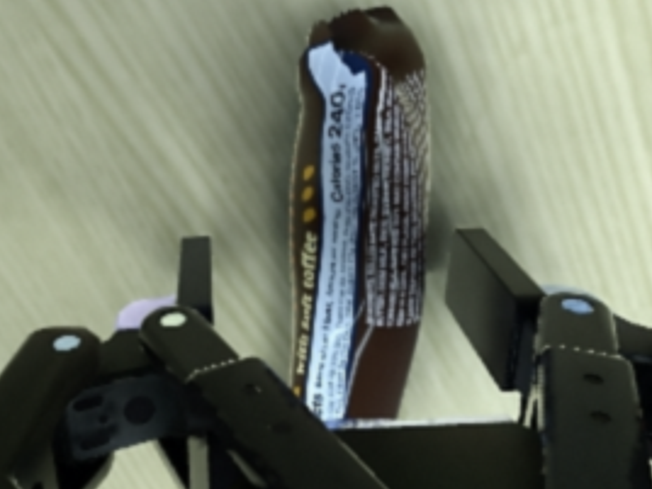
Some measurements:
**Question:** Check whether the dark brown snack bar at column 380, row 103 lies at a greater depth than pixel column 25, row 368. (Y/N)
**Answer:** Y.

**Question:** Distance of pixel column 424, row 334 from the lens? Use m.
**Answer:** Around 0.20 m.

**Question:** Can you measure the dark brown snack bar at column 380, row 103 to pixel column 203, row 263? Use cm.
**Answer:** Around 5 cm.

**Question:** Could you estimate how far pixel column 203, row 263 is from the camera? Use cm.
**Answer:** Around 15 cm.

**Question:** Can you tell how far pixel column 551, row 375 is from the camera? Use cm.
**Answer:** Around 10 cm.

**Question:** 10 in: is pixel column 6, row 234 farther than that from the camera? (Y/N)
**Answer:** N.

